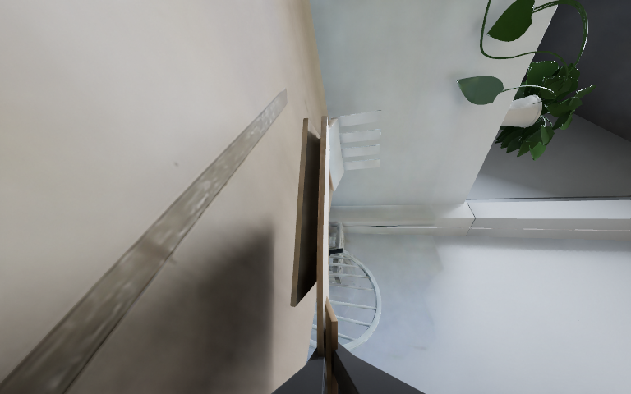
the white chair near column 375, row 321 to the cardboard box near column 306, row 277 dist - 79.2 cm
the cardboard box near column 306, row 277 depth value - 9.9 cm
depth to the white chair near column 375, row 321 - 71.7 cm
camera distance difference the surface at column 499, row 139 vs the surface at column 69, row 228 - 80.2 cm
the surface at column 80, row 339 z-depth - 9.2 cm
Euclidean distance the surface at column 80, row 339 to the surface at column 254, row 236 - 14.9 cm
